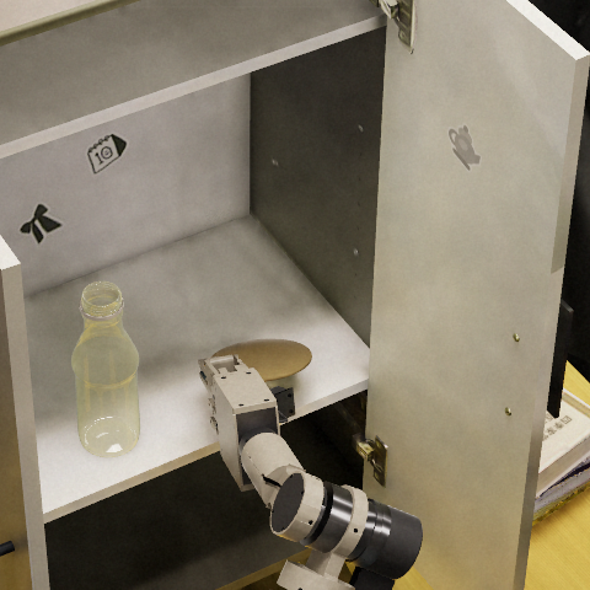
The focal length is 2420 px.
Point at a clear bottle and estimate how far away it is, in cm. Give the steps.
Position in the image: (103, 436)
Endpoints: (73, 370), (137, 368)
Size in the image = sqrt((137 - 73)^2 + (370 - 368)^2) = 64 px
Real size ≈ 5.8 cm
Depth = focal length * real size / size in the image = 2420 * 5.8 / 64 = 219.3 cm
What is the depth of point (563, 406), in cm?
263.5
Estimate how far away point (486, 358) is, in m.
2.149
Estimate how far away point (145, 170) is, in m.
2.426
